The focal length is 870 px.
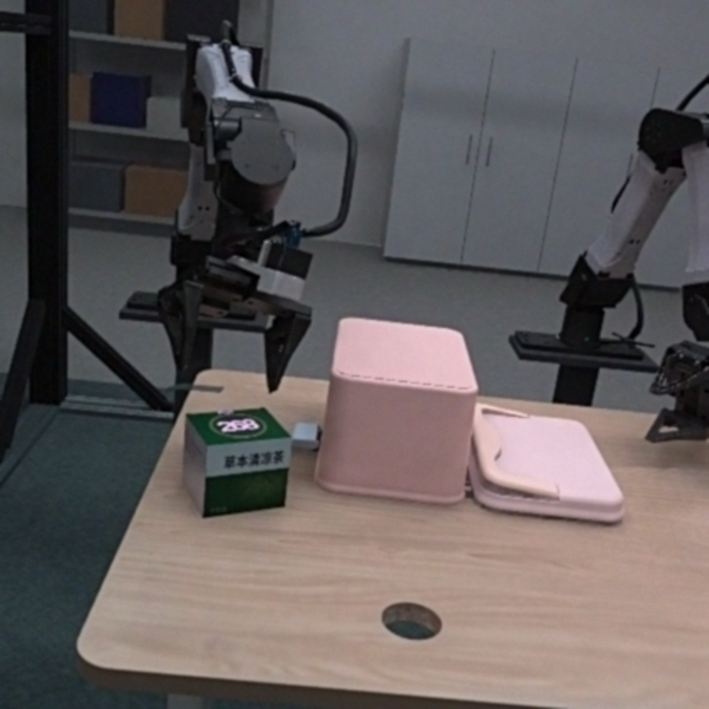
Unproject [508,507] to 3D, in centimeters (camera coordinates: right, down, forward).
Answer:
(15.6, 15.5, 87.7)

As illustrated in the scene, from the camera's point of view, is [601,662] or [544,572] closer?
[601,662]

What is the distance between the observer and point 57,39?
2.08 m

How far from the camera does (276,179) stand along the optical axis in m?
0.77

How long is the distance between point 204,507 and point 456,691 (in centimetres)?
29.5

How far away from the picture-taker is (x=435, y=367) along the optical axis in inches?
35.26

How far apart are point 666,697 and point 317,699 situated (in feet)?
0.85

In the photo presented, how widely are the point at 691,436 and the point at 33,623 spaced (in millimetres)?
1175

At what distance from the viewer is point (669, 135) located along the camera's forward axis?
1.14 meters

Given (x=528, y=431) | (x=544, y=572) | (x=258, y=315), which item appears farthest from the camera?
(x=258, y=315)

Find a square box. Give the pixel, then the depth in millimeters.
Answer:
[229,467], 799 millimeters

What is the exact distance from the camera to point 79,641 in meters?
0.63

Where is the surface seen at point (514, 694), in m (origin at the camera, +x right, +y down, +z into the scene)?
(0.116, 0.246, 0.627)

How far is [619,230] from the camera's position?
4.155 feet

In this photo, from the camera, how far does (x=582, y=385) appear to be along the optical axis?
139.5 centimetres

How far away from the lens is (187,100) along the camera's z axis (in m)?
1.07

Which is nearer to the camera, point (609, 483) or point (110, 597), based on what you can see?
point (110, 597)

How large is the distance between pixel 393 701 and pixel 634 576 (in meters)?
0.29
